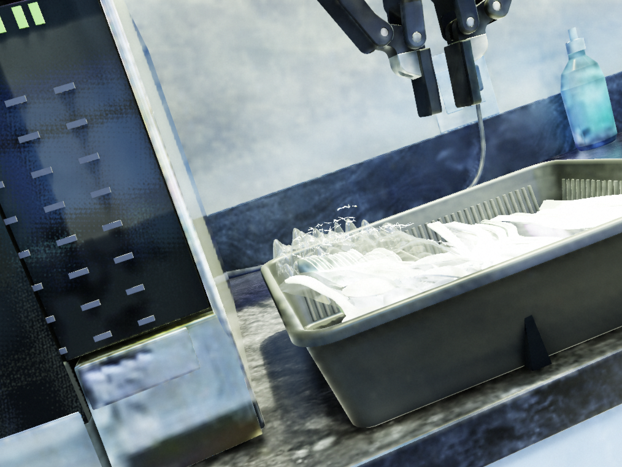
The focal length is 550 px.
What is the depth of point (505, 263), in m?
0.302
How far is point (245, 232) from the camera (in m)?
0.883
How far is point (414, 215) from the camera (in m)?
0.534
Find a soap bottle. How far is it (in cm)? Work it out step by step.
Position in the image: (594, 101)
Opposite edges: (568, 29), (598, 147)
Size in the image = sqrt((598 - 568)^2 + (147 - 29)^2) = 122 px
Physical size: about 19.8 cm
Depth = focal length * physical size / size in the image = 550 * 19.8 / 122 = 89.3 cm
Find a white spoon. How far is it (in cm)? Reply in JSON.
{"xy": [320, 286], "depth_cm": 38.5}
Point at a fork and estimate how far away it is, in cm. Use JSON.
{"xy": [457, 243], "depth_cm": 44.8}
